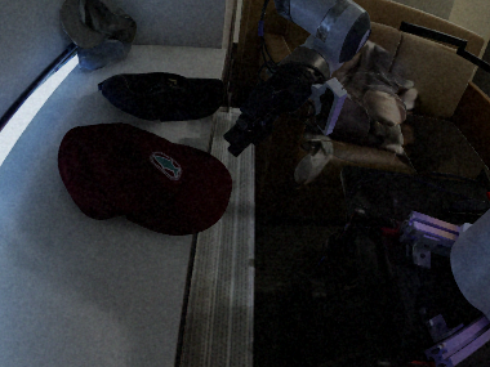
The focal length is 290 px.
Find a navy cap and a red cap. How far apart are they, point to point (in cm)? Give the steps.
Navy cap: at (155, 101), depth ≈ 51.9 cm
Red cap: at (125, 169), depth ≈ 35.5 cm
Gap in the image plane ≈ 11.9 cm
Depth gap = 51.9 - 35.5 = 16.4 cm
Straight-line distance = √(gap in the image plane² + depth gap²) = √(11.9² + 16.4²) = 20.3 cm
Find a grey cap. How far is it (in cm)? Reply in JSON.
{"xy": [78, 21], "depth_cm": 67.6}
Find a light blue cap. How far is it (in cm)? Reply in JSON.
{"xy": [115, 47], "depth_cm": 72.8}
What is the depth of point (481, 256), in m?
0.273
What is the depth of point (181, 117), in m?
0.566
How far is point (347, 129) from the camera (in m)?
0.961
